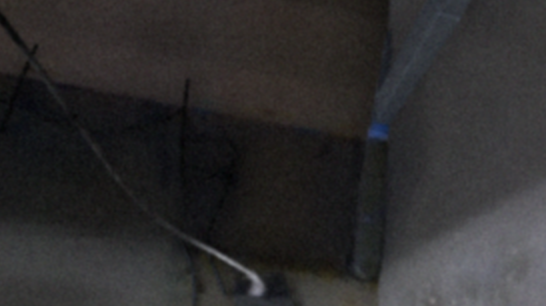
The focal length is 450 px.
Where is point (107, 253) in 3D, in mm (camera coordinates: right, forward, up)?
(-285, 879, -180)

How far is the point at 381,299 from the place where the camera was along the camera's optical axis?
0.853m

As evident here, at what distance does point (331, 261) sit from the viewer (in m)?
0.897

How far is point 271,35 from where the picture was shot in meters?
1.142

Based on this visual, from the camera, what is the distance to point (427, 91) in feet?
2.619

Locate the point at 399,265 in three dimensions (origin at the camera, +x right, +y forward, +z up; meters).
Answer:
(0.235, 0.786, -0.201)

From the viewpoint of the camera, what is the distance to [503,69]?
53.1 centimetres

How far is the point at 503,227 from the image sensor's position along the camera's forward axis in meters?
0.472

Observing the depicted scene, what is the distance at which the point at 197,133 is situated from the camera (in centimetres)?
100.2

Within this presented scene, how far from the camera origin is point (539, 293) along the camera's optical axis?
0.393 m

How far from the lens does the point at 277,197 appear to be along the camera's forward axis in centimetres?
95.0
